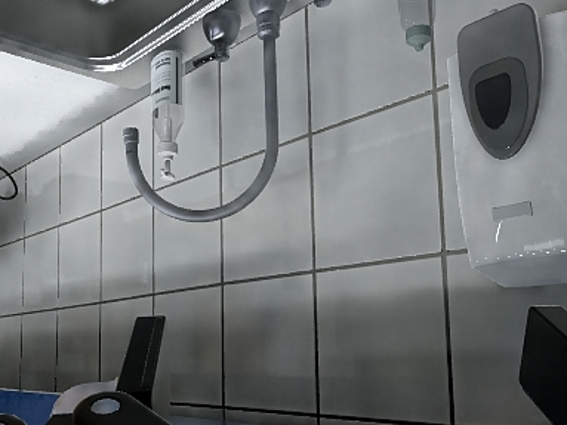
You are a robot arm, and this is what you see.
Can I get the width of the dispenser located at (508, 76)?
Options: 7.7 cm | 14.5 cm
7.7 cm
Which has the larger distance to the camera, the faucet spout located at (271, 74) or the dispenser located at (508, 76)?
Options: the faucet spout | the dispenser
the faucet spout
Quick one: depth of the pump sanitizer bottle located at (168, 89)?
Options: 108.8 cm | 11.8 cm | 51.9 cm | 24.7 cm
108.8 cm
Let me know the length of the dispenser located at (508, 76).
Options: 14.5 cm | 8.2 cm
14.5 cm
